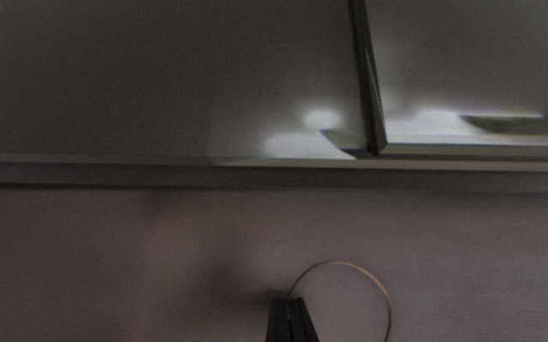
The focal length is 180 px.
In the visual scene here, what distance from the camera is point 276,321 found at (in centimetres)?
11.8

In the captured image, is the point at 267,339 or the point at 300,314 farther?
the point at 300,314

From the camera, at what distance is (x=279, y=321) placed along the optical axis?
119 millimetres

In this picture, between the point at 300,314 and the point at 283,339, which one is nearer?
the point at 283,339

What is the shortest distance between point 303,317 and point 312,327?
1.0 cm

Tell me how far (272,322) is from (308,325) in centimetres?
2.3

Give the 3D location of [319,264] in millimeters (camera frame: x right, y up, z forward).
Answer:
(37, -75, 144)

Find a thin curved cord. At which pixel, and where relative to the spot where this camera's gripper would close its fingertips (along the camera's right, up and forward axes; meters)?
(382, 287), offset (0.075, 0.020, 0.001)

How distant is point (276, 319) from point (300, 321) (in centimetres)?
1.7

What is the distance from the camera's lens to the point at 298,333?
11.0cm

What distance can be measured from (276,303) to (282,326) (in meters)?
0.024

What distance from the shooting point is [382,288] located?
0.143 metres

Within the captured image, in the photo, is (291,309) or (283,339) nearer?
(283,339)

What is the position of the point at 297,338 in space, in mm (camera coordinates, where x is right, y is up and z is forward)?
(14, -99, 106)

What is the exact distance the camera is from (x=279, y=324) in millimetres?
117

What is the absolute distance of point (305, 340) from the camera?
104mm

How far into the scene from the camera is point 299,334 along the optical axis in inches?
4.28

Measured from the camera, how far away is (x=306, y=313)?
12.6cm
